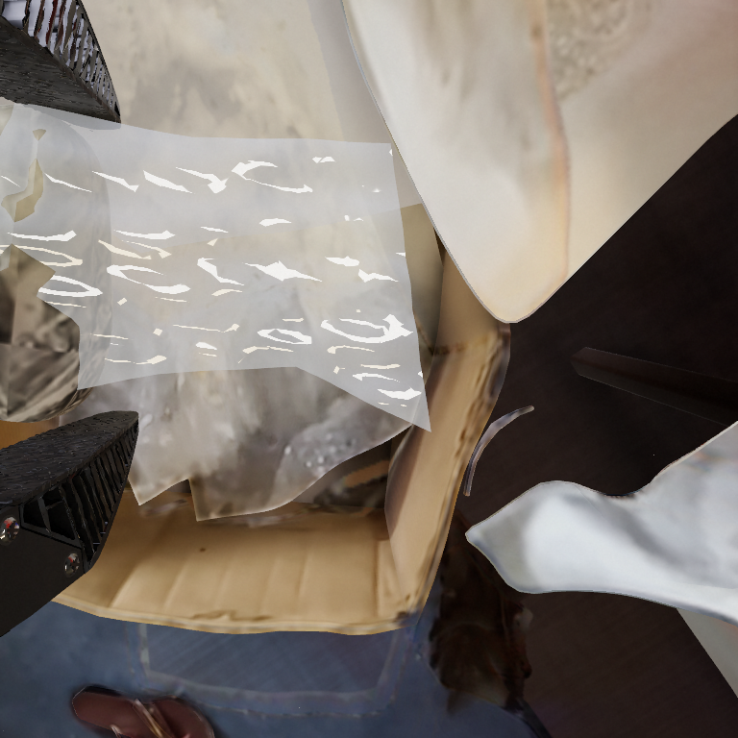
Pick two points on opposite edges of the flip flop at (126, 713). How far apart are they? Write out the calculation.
Actual size ~ 22.1 cm
Opposite edges: (74, 708), (209, 723)
Size in pixels = sqrt((209 - 74)**2 + (723 - 708)**2) = 136 px
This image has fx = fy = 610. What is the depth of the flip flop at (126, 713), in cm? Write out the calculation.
Distance = focal length * actual size / size in pixels = 610 * 22.1 / 136 = 99.1 cm
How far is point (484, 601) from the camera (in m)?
1.013
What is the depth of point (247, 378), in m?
0.351
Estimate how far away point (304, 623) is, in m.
0.310
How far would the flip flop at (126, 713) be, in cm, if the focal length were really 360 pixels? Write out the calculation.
Distance = focal length * actual size / size in pixels = 360 * 22.1 / 136 = 58.5 cm
